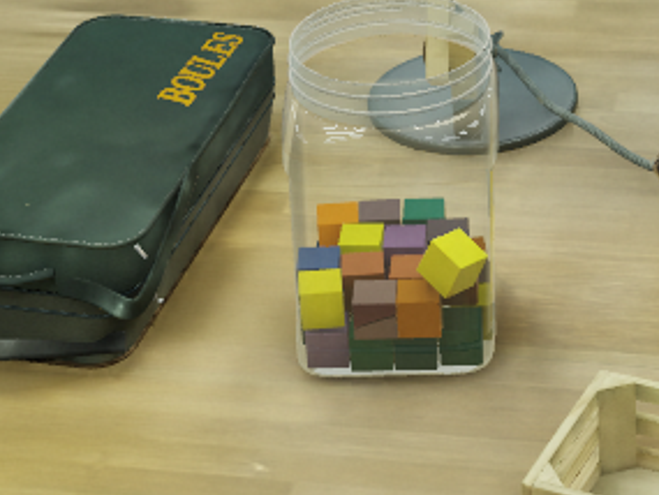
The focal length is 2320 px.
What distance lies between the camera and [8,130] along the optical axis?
1490 millimetres

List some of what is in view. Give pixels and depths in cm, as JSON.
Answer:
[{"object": "dark green case", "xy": [135, 179], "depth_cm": 142.5}, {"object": "clear jar", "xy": [405, 107], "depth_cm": 127.2}]

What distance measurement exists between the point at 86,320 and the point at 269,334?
113mm

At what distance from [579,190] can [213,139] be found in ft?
0.812

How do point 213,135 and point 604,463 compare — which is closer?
point 604,463

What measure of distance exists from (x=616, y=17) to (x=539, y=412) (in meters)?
0.506

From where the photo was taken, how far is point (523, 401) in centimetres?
133.7

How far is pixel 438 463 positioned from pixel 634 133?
0.391 m

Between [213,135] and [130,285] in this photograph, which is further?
[213,135]

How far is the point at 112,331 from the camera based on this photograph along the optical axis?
1386 mm

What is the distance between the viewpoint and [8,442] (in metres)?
1.339

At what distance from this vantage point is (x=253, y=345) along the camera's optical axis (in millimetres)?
1406

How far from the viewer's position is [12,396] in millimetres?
1378

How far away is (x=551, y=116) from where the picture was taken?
1603mm

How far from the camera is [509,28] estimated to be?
1741 millimetres

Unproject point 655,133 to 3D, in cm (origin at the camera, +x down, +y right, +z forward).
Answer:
(-7.9, 22.4, 159.2)

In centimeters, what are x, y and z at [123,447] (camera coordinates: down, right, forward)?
(11.4, -11.8, 132.7)
